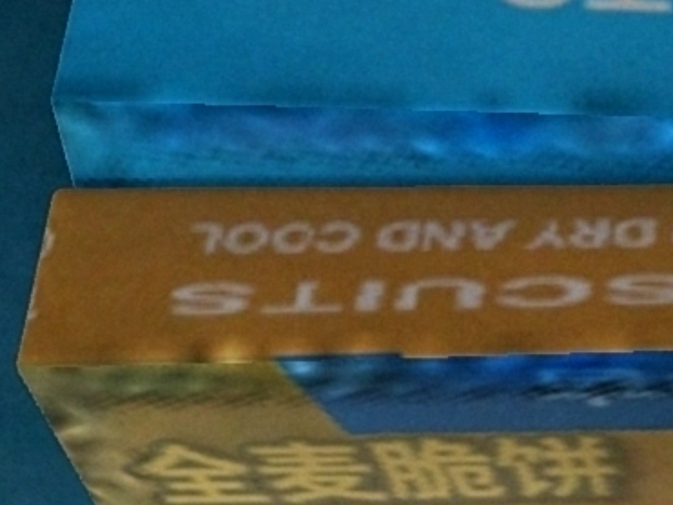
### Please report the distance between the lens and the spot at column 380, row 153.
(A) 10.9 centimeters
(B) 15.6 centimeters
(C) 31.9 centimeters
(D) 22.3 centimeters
B

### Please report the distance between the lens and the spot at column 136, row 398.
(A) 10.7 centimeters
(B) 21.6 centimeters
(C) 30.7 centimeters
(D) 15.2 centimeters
D

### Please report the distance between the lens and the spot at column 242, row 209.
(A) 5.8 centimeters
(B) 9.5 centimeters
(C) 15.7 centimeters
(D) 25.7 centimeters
C

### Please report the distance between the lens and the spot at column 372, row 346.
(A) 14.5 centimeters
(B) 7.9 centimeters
A

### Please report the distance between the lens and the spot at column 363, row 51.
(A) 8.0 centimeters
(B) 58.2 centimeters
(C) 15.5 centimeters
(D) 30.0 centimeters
C

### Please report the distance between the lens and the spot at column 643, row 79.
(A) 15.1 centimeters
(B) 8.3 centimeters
A

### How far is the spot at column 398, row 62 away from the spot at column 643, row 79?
2.2 centimeters.

